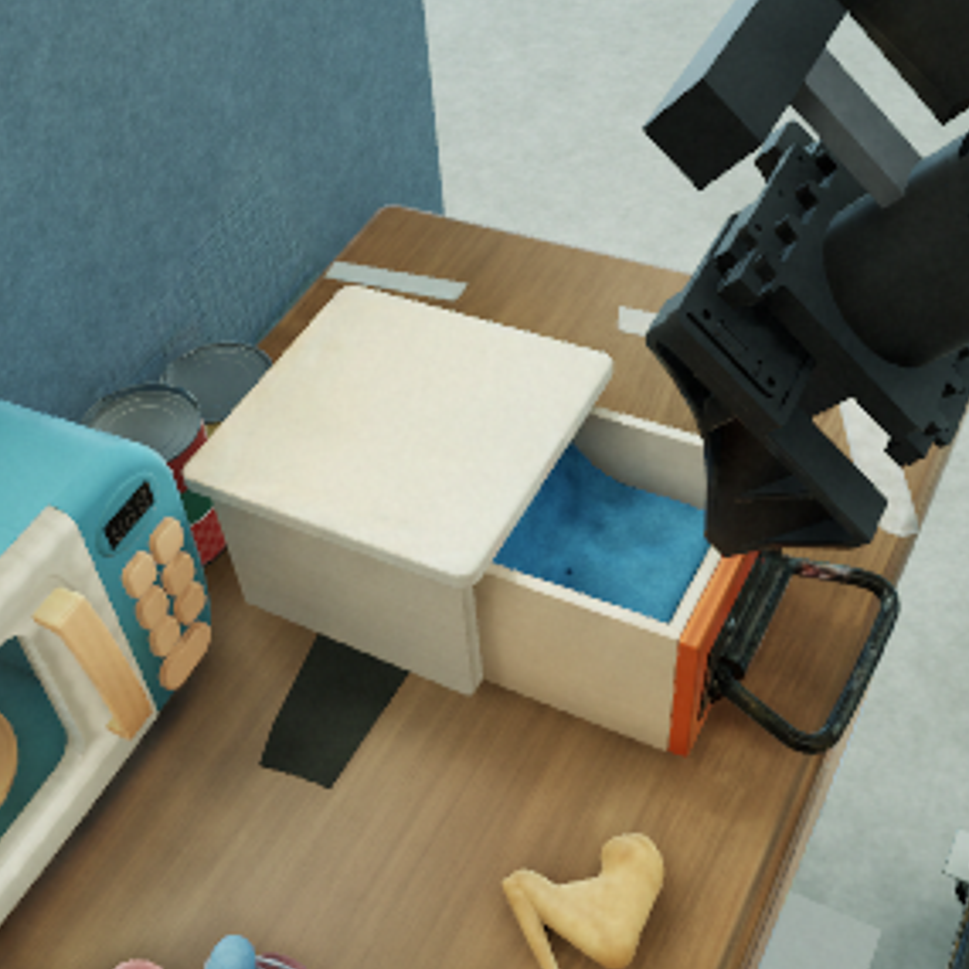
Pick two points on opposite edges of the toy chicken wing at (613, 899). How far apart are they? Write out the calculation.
Physical size ≈ 6.0 cm
Edges: (527, 938), (662, 878)
Apparent size = √((662 - 527)² + (938 - 878)²) = 148 px
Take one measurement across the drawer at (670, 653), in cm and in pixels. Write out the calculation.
Physical size ≈ 17.6 cm
Edges: (480, 658), (883, 648)
Apparent size = √((883 - 480)² + (658 - 648)²) = 403 px
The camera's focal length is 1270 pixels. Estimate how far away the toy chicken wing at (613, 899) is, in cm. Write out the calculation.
Distance from the camera = focal length · physical size / apparent size = 1270 · 6.0 / 148 = 51.5 cm
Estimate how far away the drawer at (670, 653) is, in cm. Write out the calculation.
Distance from the camera = focal length · physical size / apparent size = 1270 · 17.6 / 403 = 55.5 cm
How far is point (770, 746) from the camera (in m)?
0.563
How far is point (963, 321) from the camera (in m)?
0.374
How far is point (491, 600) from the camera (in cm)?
55.1
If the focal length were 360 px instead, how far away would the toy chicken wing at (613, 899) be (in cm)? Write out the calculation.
Distance from the camera = focal length · physical size / apparent size = 360 · 6.0 / 148 = 14.6 cm
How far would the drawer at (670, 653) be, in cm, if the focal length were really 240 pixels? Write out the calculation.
Distance from the camera = focal length · physical size / apparent size = 240 · 17.6 / 403 = 10.5 cm
